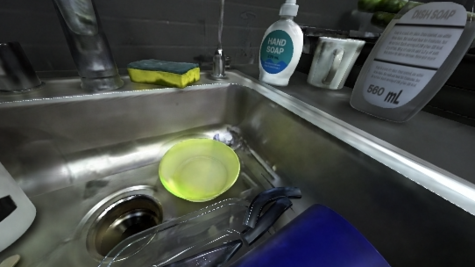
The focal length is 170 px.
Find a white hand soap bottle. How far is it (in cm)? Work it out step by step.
Location: (285, 48)
Opposite edges: (269, 26), (303, 35)
Size in the image = √((303 - 269)² + (35 - 26)²) = 35 px
True size ≈ 6.0 cm
Depth = focal length · true size / size in the image = 170 · 6.0 / 35 = 29.1 cm
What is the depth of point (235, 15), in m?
0.424
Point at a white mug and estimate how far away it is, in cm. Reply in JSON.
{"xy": [332, 56], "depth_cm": 30.8}
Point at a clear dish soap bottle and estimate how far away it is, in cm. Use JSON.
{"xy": [452, 12], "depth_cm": 16.8}
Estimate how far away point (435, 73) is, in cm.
18.9
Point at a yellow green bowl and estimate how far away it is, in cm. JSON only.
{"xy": [208, 164], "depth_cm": 30.4}
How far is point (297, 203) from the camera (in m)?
0.247
